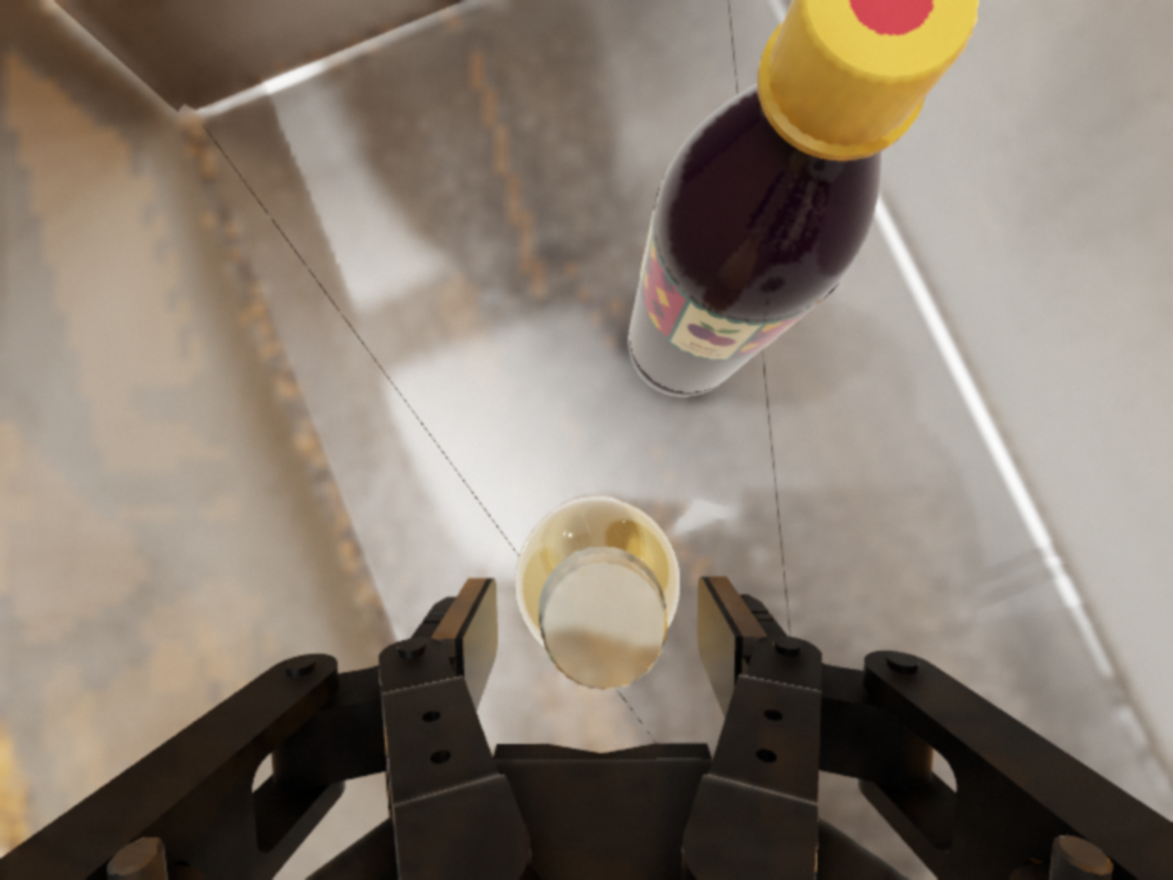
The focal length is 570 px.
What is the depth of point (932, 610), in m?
0.32
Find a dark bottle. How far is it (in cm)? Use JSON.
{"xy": [741, 269], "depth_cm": 14.9}
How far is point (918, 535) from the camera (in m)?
0.32
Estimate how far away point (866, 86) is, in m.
0.10
